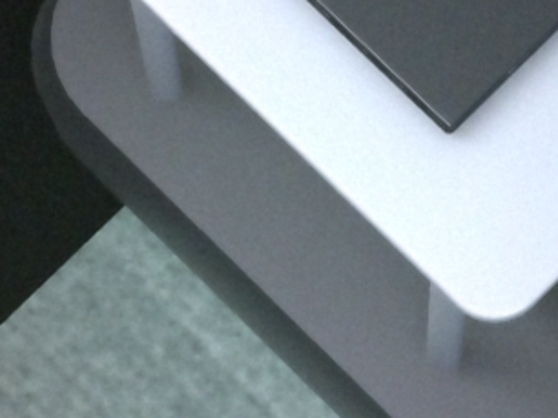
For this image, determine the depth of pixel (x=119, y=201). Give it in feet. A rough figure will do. About 9 feet
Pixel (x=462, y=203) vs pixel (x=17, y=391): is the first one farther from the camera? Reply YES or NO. NO
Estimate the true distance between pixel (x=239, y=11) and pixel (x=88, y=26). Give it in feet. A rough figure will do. About 2 feet
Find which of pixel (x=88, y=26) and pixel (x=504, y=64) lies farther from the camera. Pixel (x=88, y=26)
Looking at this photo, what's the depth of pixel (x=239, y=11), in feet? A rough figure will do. About 6 feet
